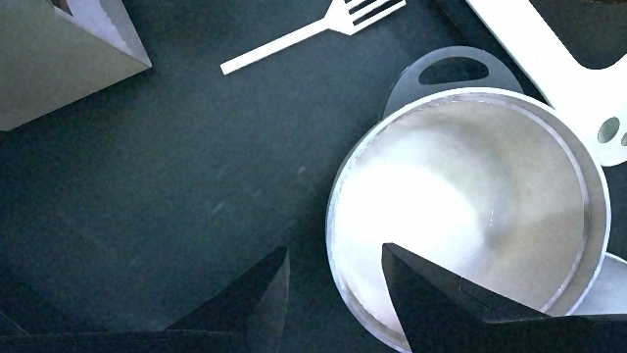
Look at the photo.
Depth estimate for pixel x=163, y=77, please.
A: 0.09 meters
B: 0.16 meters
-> B
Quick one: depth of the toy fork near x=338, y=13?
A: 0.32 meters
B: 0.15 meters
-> B
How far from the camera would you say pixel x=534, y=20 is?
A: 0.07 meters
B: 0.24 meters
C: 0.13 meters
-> C
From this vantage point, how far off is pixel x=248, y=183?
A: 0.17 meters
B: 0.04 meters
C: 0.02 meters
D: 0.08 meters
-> A
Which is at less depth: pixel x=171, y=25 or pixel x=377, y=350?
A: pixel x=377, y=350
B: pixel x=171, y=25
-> B
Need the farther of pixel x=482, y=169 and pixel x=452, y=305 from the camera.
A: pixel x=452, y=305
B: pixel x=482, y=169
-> B
